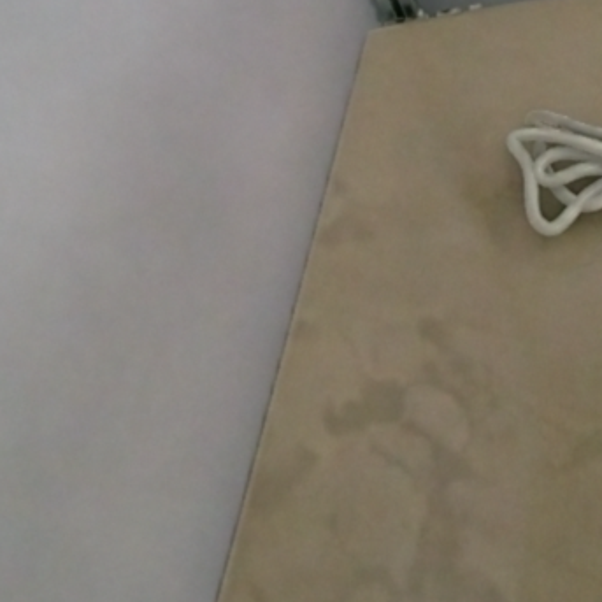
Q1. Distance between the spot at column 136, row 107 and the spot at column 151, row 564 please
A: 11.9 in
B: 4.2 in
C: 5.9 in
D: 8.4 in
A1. D

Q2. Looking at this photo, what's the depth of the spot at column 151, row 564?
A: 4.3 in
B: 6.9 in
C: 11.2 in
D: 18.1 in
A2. C

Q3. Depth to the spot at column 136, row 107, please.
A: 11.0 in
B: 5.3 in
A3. A

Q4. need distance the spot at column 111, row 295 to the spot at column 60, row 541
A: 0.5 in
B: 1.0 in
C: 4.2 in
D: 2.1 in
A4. C

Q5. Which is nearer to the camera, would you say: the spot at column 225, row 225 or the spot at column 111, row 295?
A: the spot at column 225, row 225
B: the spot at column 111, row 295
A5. B

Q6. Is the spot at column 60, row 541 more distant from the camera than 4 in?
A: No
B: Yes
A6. B

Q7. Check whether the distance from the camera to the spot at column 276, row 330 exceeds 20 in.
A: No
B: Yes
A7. A

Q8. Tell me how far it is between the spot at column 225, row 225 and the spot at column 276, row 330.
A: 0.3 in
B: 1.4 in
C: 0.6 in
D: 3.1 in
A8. D

